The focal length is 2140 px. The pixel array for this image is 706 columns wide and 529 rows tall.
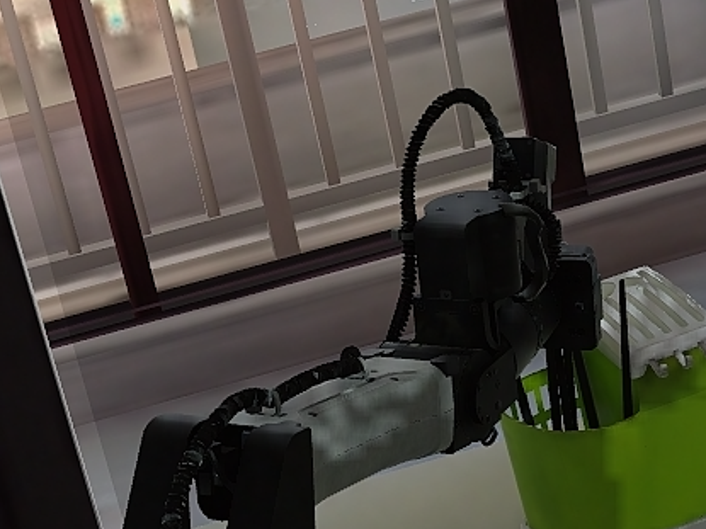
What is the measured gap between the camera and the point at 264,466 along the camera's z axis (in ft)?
3.591

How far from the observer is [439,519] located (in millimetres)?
1785

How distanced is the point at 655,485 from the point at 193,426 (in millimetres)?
614

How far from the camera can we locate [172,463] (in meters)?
1.122

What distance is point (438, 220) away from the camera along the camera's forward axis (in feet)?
4.346

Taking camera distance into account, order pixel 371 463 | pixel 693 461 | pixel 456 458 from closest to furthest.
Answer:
pixel 371 463, pixel 693 461, pixel 456 458

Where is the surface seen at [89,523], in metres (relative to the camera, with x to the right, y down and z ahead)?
(-0.253, 0.248, 2.052)

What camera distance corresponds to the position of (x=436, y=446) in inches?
49.72

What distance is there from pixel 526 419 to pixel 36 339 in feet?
1.683

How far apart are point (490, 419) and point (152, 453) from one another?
10.16 inches

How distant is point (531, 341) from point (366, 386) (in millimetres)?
192

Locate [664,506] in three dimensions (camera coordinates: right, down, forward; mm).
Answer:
(242, 188, 1657)

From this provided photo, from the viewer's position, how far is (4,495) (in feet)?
6.633

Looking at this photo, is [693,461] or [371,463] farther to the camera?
[693,461]

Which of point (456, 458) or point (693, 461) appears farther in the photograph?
point (456, 458)

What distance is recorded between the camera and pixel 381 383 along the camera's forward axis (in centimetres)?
123.0

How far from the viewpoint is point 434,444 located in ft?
4.137

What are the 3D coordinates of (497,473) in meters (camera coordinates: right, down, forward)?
(0.124, 0.180, 1.833)

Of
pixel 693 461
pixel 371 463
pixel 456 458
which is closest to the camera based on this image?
pixel 371 463

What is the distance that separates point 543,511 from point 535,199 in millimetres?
362

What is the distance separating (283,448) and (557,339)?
1.311ft

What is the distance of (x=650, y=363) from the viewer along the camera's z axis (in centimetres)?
158.7
